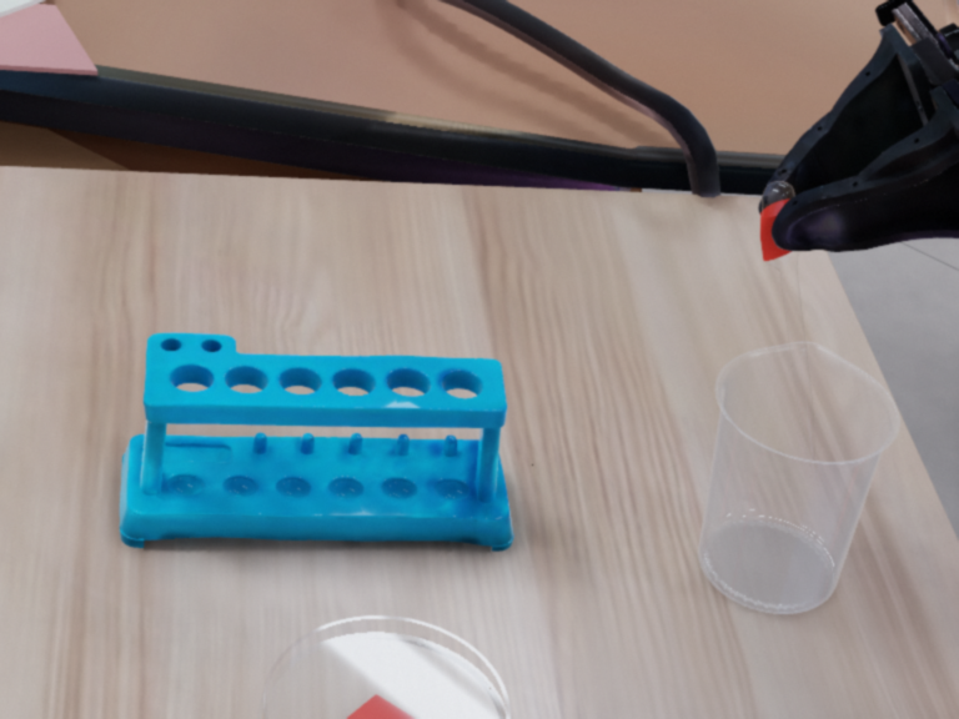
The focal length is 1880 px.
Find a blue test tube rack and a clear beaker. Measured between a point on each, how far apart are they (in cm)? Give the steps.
Blue test tube rack: pixel (311, 471), depth ≈ 81.7 cm
Clear beaker: pixel (802, 504), depth ≈ 75.9 cm
Offset across the image ≈ 20.3 cm
Depth offset = 81.7 - 75.9 = 5.8 cm
Total distance = √(offset across the image² + depth offset²) = √(20.3² + 5.8²) = 21.1 cm
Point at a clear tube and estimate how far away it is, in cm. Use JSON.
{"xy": [769, 207], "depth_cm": 70.5}
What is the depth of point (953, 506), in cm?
206.5
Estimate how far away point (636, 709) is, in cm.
75.0
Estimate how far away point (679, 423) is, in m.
0.901
